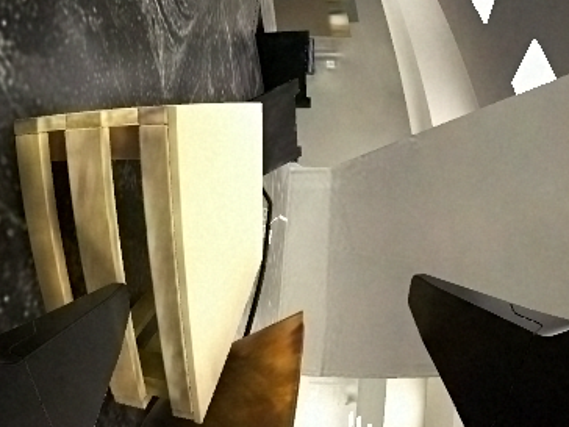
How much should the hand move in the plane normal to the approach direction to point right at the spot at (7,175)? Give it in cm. 8.5 cm left, then 3.6 cm up
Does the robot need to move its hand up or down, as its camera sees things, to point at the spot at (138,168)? up
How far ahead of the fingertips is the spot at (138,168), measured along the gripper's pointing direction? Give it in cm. 10.4 cm
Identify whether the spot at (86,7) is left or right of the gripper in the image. left
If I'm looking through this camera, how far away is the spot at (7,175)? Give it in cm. 10.5 cm
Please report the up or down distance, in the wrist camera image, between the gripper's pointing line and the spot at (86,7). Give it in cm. 10.1 cm up
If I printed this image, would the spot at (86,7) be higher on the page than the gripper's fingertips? yes
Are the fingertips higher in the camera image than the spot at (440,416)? yes
